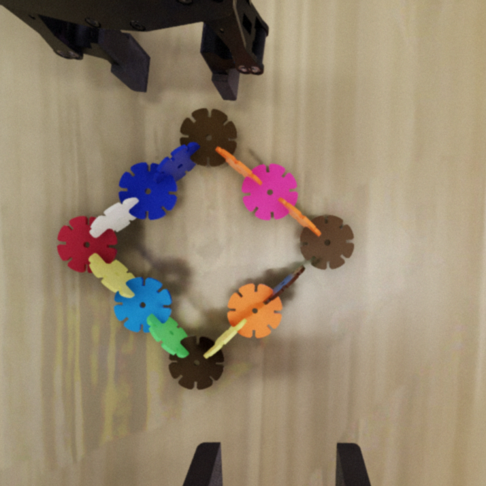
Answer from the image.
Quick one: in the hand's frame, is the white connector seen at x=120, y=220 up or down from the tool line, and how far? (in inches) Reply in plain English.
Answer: For the arm to point straight at the white connector seen at x=120, y=220, its up/down shift in the gripper's frame is 3.2 in up.
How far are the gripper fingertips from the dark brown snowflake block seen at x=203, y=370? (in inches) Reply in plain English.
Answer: About 3.6 in straight-line.
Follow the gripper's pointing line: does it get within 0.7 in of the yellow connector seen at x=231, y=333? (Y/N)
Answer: N.
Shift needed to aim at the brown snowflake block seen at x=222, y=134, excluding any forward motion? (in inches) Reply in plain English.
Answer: The offset is 1.3 in to the left and 5.0 in up.
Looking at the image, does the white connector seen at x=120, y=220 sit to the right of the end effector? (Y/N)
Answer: N.
